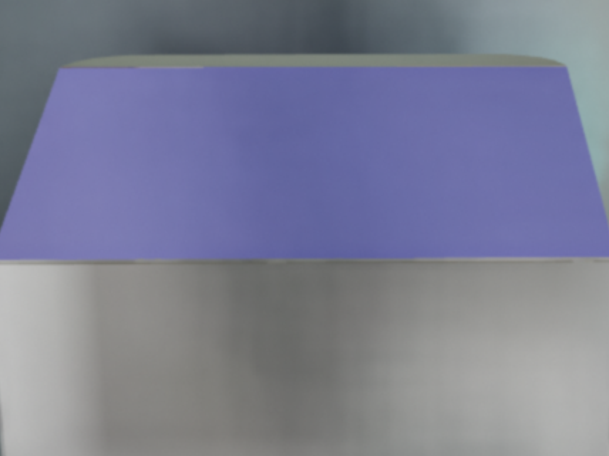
Please tell me the depth of pixel (551, 107) as seen from the camera. Answer in centimeters. Return JSON.
Answer:
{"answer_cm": 9.8}
Please tell me the depth of pixel (249, 323) as seen from the camera. Answer in centimeters. Return JSON.
Answer:
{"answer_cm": 8.6}
Please tell me the depth of pixel (265, 22) as seen from the camera. Answer in centimeters. Return JSON.
Answer:
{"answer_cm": 15.7}
Please tell me the depth of pixel (313, 61) as seen from the camera. Answer in centimeters. Return JSON.
Answer:
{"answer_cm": 10.9}
Please tell me the depth of pixel (306, 253) as seen from the camera. Answer in centimeters. Return JSON.
Answer:
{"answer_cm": 8.5}
